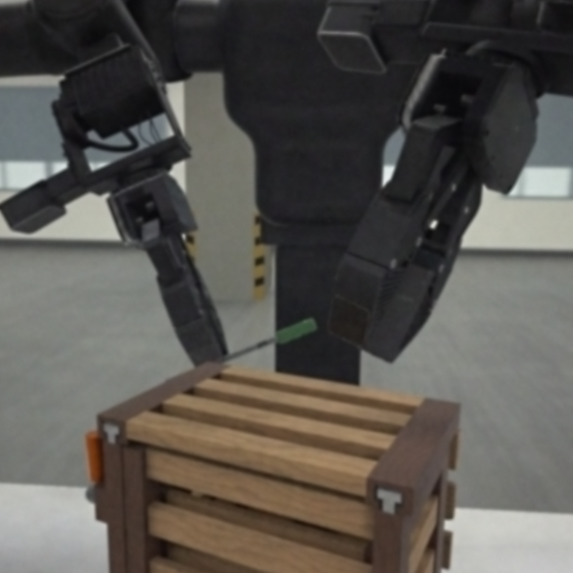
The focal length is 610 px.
<question>Which lies at a shorter distance from the camera: the point at <412, 10> or the long flat bar at <281, 339>?
(A) the point at <412, 10>
(B) the long flat bar at <281, 339></question>
<answer>(A) the point at <412, 10></answer>
<question>Can you tell how far the slatted wooden structure at <305, 413> is from the camera?
(A) 32.7 cm
(B) 59.6 cm</question>
<answer>(A) 32.7 cm</answer>
<question>What depth would a depth sensor at the camera report for the point at <99, 457>?
(A) 8.5 cm
(B) 16.5 cm
(C) 32.3 cm</question>
<answer>(C) 32.3 cm</answer>
